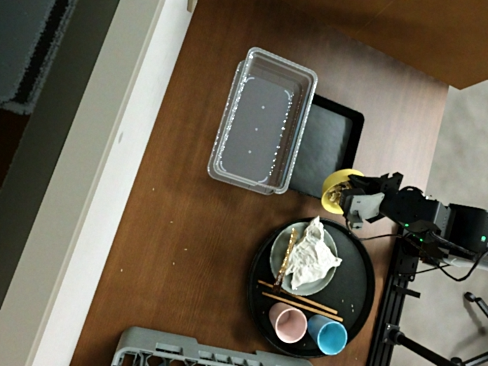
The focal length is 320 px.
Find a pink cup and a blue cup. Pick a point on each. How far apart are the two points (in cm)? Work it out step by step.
Pink cup: pixel (284, 324), depth ≈ 81.3 cm
Blue cup: pixel (335, 334), depth ≈ 80.9 cm
Offset across the image ≈ 12.8 cm
Depth offset = 81.3 − 80.9 = 0.4 cm
Distance = √(offset across the image² + depth offset²) = √(12.8² + 0.4²) = 12.8 cm
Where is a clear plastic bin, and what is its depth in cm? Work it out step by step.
Location: (274, 138)
Edges: (247, 184), (286, 59)
Span in pixels = √((286 − 247)² + (184 − 59)²) = 131 px
True span ≈ 31.2 cm
Distance = focal length × true span ÷ span in pixels = 320 × 31.2 ÷ 131 = 76.2 cm
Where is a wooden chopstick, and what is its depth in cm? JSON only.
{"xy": [264, 293], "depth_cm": 81.1}
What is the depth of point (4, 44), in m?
0.213
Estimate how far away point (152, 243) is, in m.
0.765
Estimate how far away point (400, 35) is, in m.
0.859
